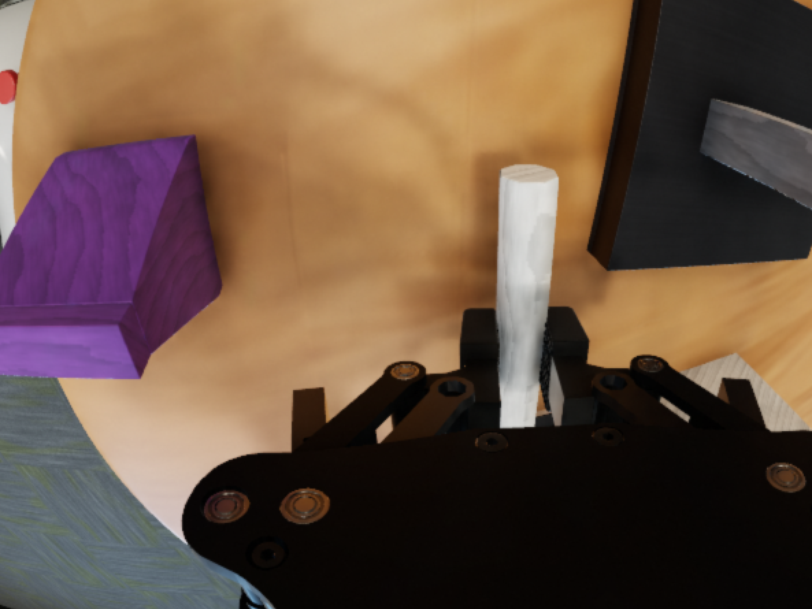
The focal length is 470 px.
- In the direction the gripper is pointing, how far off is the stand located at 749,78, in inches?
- 0.4 inches
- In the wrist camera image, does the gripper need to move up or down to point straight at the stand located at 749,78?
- Up
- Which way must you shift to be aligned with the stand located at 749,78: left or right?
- Right
